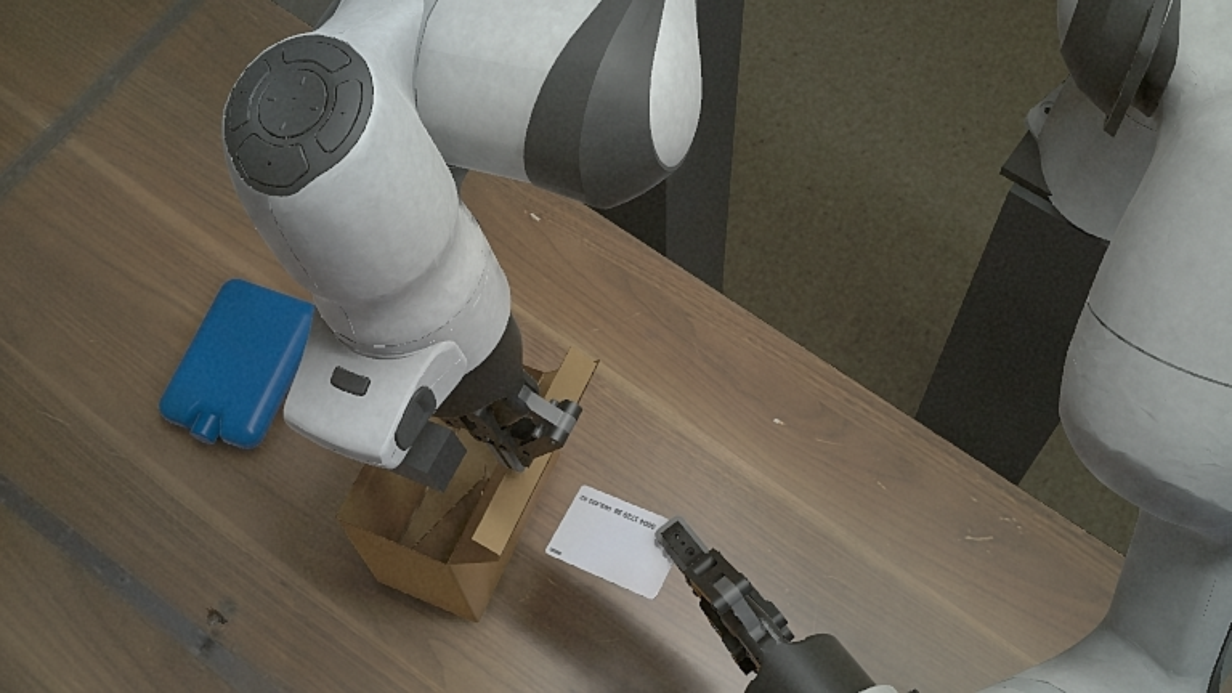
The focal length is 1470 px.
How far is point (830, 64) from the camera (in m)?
2.350
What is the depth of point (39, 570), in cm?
113.7
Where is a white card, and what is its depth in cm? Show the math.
Position in the image: (594, 518)
Opposite edges: (600, 577), (632, 505)
Apparent size = sqrt((632 - 600)^2 + (577 - 505)^2) = 79 px
Actual size ≈ 5.3 cm
Depth = focal length * actual size / apparent size = 1470 * 5.3 / 79 = 98.6 cm
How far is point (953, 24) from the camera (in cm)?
237.5
